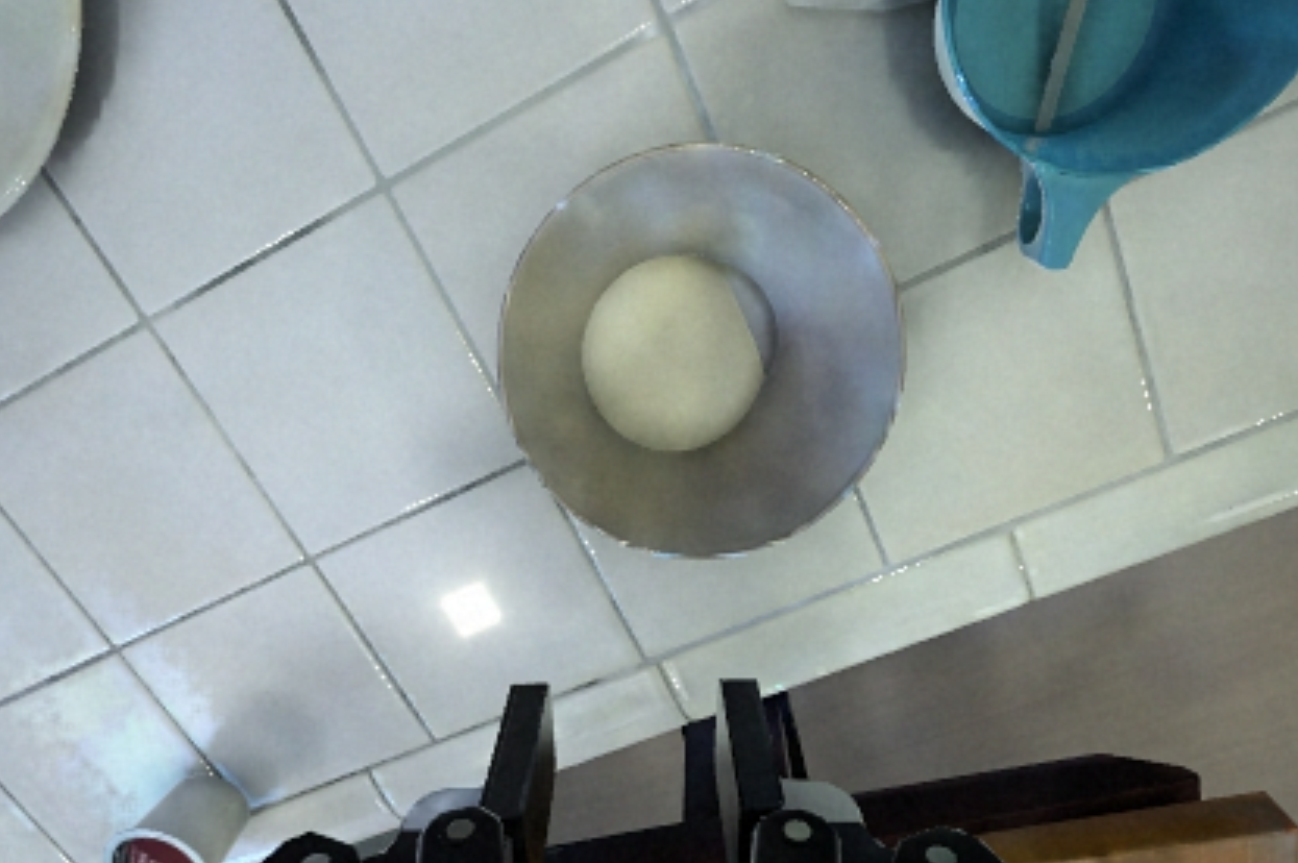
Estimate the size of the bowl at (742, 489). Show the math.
Physical span ≈ 12.8 cm
Opposite edges: (702, 140), (702, 558)
Apparent span = 558 - 140 = 418 px
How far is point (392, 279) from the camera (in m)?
0.303
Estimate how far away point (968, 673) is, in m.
1.408
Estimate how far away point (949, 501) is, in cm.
32.2
